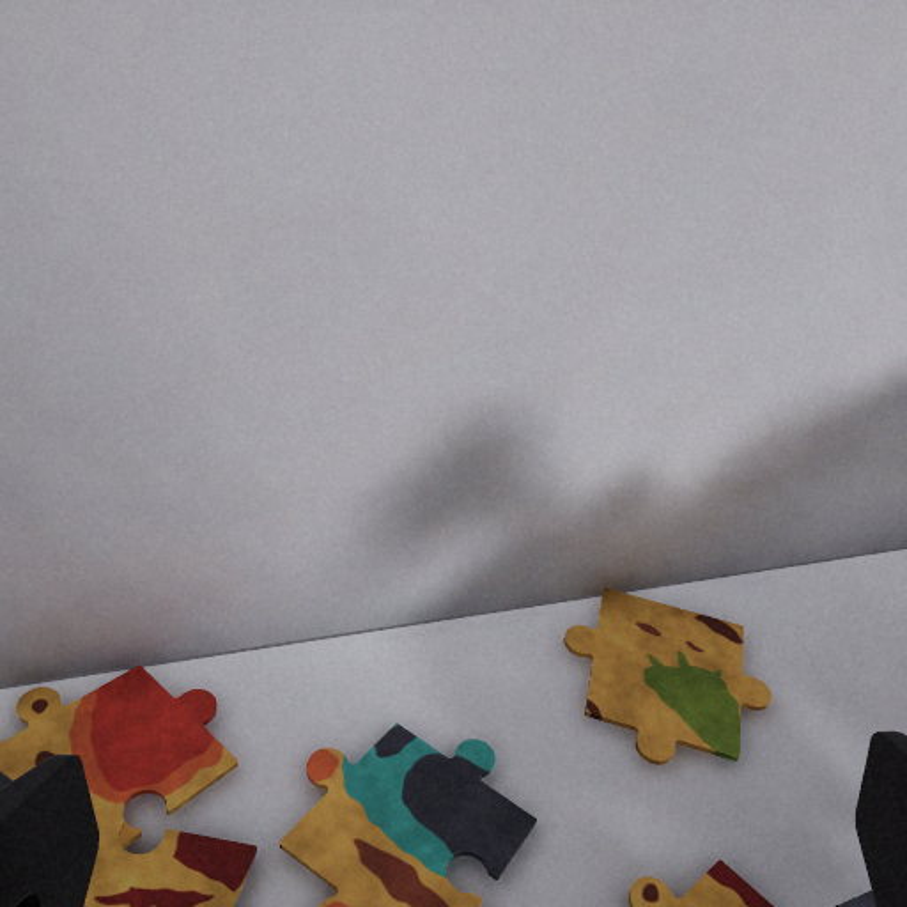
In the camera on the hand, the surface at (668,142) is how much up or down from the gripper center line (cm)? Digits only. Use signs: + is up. 4.5
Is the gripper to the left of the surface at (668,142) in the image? Yes
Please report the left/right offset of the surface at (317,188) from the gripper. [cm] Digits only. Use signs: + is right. -3.9
